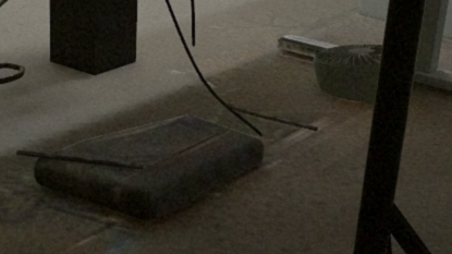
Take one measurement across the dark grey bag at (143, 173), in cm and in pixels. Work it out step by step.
Actual span ≈ 35.6 cm
Endpoints: (63, 193), (263, 144)
Span in pixels = √((263 − 63)² + (193 − 144)²) = 206 px
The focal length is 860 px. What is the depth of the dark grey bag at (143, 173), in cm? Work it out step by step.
Depth = focal length × actual span / span in pixels = 860 × 35.6 / 206 = 148.6 cm
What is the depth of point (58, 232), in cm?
124.7
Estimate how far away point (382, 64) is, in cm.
58.7
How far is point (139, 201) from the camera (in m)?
1.27
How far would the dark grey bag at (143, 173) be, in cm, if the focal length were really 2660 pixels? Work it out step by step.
Depth = focal length × actual span / span in pixels = 2660 × 35.6 / 206 = 459.7 cm
